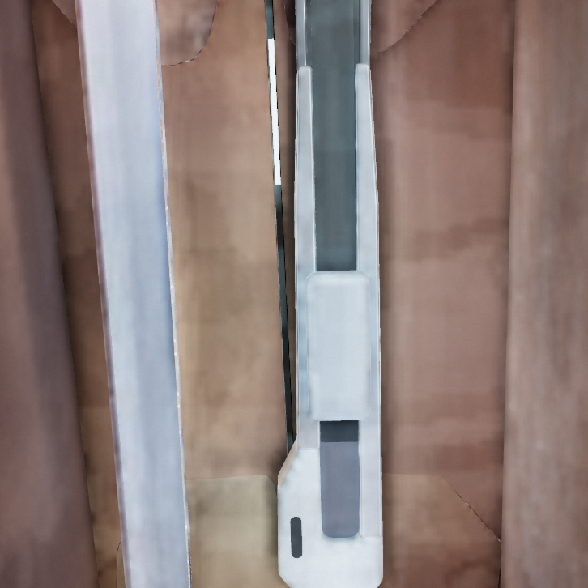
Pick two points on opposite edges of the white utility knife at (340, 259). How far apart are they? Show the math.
Physical span ≈ 1.8 cm
Edges: (295, 259), (379, 259)
Apparent span = 379 − 295 = 84 px
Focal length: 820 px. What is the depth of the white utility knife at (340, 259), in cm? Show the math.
Distance = focal length × physical span ÷ apparent span = 820 × 1.8 ÷ 84 = 17.6 cm
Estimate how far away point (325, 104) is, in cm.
17.1
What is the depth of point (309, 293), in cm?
17.6
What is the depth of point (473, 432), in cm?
19.9
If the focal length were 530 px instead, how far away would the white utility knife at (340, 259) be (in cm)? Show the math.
Distance = focal length × physical span ÷ apparent span = 530 × 1.8 ÷ 84 = 11.4 cm
